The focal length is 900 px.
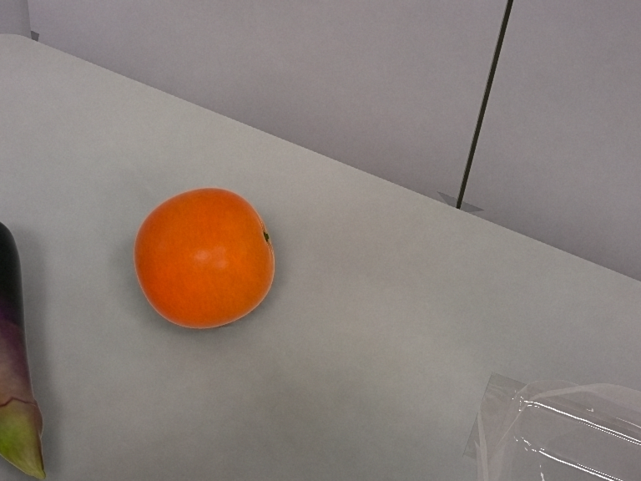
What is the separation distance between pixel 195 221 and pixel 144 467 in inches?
4.98

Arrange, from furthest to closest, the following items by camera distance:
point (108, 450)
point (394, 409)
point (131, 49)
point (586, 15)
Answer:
point (131, 49)
point (586, 15)
point (394, 409)
point (108, 450)

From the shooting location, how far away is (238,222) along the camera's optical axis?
473 mm

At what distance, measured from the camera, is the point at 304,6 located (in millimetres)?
609

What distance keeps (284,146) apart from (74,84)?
18.0 cm

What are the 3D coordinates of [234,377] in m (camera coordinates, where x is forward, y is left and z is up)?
(0.488, 0.047, -0.074)

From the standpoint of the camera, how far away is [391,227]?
1.969ft

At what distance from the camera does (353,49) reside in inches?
23.94

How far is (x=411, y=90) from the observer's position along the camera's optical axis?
0.60 metres

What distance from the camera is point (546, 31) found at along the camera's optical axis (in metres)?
0.54

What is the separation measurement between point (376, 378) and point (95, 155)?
0.27 m

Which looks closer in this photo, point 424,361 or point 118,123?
point 424,361

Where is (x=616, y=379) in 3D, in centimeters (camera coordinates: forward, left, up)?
(51.3, -16.8, -7.9)

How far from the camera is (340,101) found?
635mm

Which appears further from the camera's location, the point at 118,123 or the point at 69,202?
the point at 118,123

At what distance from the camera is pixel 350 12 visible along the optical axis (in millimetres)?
594

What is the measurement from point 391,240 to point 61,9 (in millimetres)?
349
